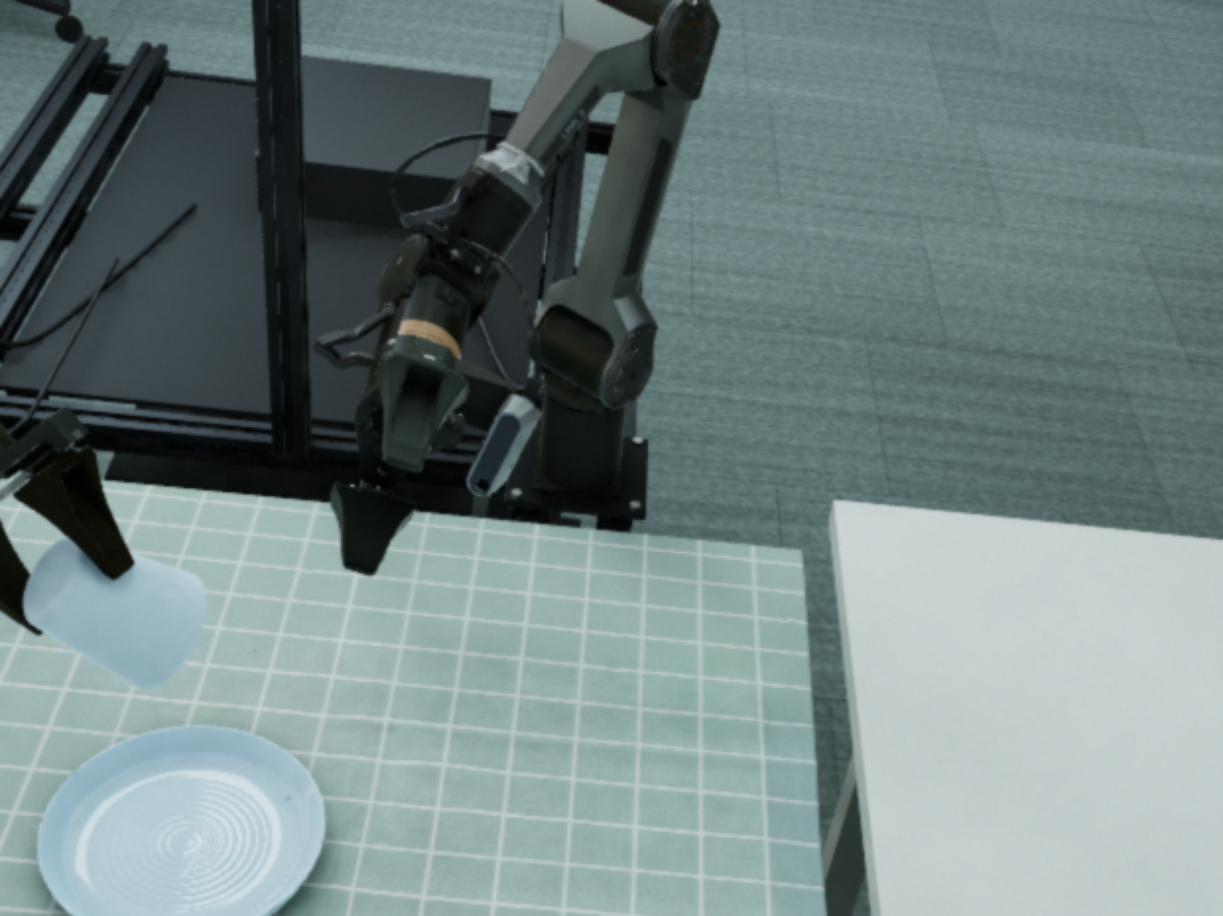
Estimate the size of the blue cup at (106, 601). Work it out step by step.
True size ≈ 10.1 cm
Edges: (35, 566), (194, 646)
Apparent size = √((194 − 35)² + (646 − 566)²) = 178 px
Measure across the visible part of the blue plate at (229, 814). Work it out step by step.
True size ≈ 18.4 cm
Edges: (37, 836), (324, 836)
Apparent size = 324 − 37 = 287 px
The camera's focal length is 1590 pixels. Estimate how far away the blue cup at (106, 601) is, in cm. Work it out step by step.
Distance from the camera = focal length × true size / apparent size = 1590 × 10.1 / 178 = 90.2 cm
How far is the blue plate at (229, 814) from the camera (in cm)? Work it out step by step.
Distance from the camera = focal length × true size / apparent size = 1590 × 18.4 / 287 = 101.9 cm
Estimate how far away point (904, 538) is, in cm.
142.0
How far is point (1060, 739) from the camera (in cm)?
125.5
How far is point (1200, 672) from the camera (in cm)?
133.7
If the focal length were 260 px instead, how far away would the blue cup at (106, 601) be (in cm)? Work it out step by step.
Distance from the camera = focal length × true size / apparent size = 260 × 10.1 / 178 = 14.8 cm
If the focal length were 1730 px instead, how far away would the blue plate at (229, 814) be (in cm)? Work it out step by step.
Distance from the camera = focal length × true size / apparent size = 1730 × 18.4 / 287 = 110.9 cm
